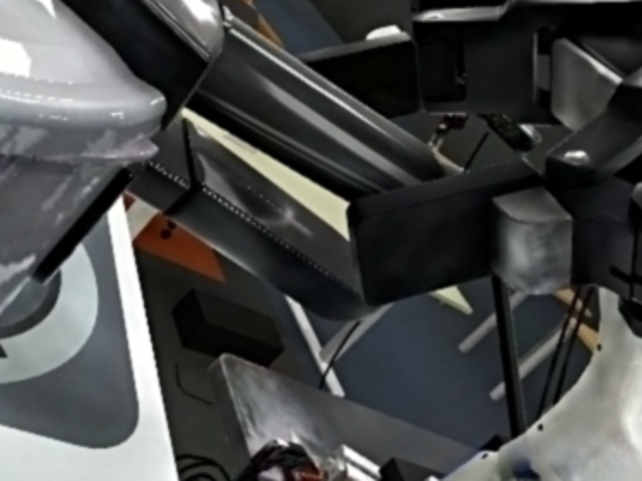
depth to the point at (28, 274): 5.6 in
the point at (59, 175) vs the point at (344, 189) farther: the point at (344, 189)
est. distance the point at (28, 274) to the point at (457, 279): 3.2 in
